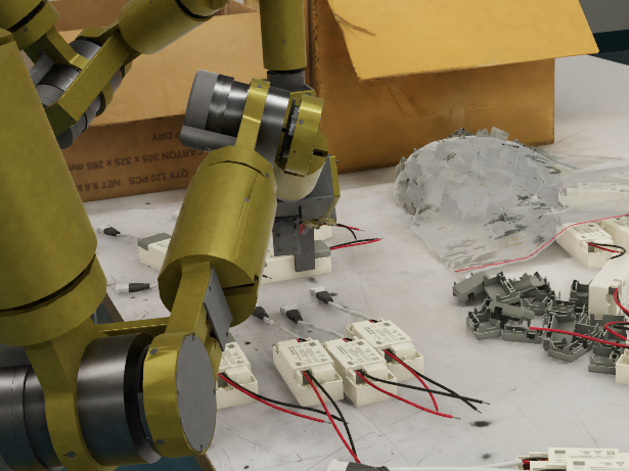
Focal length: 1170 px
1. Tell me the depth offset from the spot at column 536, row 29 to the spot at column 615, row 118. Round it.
Around 1 foot
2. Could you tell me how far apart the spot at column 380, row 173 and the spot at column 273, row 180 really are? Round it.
Around 3 feet
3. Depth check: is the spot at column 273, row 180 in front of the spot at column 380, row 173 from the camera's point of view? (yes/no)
Yes
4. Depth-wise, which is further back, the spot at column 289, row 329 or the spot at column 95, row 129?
The spot at column 95, row 129
